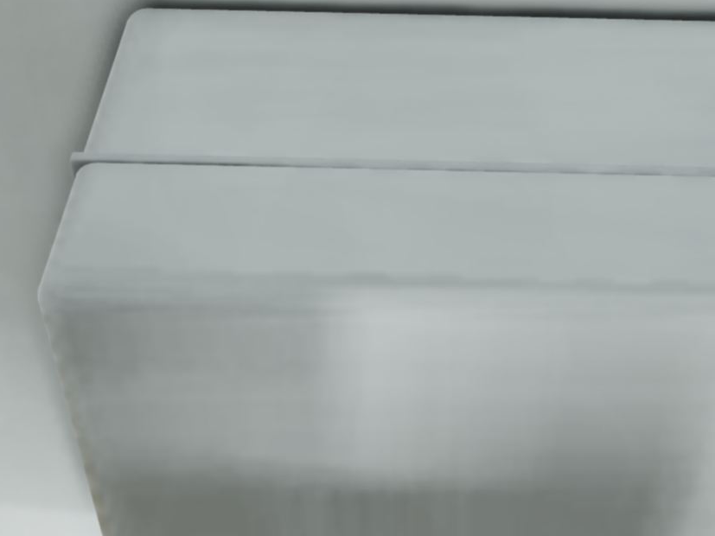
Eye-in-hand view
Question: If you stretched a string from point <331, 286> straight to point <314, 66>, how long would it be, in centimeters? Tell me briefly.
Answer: In the real scene, point <331, 286> and point <314, 66> are separated by 2.4 cm, point to point.

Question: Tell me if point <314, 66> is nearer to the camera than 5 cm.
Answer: no

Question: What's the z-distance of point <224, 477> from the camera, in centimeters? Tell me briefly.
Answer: Point <224, 477> lies at roughly 9.1 cm from the camera.

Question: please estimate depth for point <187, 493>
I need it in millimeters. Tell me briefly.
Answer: The camera sees point <187, 493> at a depth of 93 mm.

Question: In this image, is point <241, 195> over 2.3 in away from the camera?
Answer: yes

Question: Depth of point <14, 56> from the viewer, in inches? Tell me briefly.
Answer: The camera is separated from point <14, 56> by 4.3 in.

